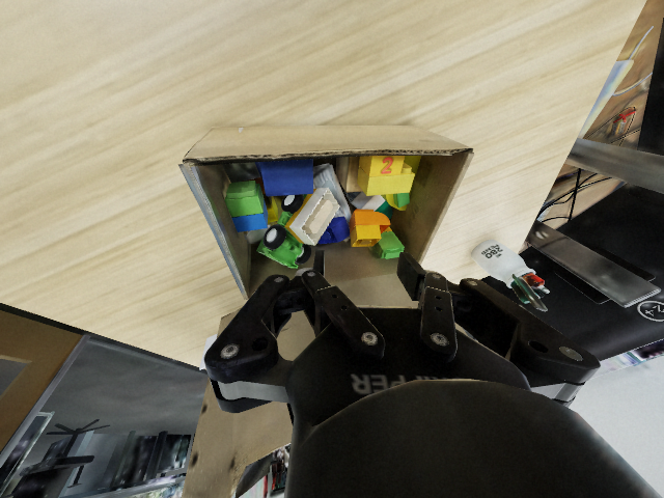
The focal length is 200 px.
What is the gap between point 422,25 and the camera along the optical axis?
19.3cm

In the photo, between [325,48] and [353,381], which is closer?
[353,381]

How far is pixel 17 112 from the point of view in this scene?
0.567 ft

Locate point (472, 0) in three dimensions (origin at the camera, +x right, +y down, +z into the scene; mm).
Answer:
(134, -238, 190)

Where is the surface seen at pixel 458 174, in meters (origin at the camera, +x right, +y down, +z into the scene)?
(0.119, -0.070, 0.187)

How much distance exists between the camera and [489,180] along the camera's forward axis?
33.7 cm

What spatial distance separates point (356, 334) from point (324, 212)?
181mm

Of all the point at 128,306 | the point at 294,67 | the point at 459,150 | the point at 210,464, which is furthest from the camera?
the point at 128,306

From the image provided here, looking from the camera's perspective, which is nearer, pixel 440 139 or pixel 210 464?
pixel 210 464

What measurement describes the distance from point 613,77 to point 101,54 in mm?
967

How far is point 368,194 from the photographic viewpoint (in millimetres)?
196

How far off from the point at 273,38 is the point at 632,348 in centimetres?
95.4

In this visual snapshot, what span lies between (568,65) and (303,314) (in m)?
0.443

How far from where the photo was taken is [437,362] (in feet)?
0.231

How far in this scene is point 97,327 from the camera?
0.361 meters

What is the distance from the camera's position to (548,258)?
66.3cm

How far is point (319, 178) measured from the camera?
24.4cm
